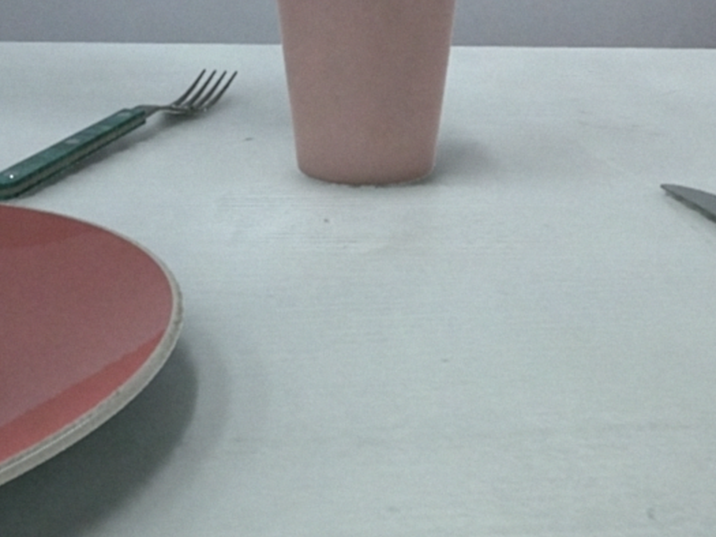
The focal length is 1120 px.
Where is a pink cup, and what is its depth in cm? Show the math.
Position in the image: (367, 3)
Edges: (279, 24), (452, 30)
Size in the image = sqrt((452 - 279)^2 + (30 - 24)^2) = 173 px
Real size: about 7.2 cm
Depth = focal length * real size / size in the image = 1120 * 7.2 / 173 = 46.6 cm
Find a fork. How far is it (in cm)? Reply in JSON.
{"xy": [108, 128], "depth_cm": 50.8}
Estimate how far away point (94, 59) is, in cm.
74.0
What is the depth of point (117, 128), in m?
0.515
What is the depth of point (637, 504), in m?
0.243
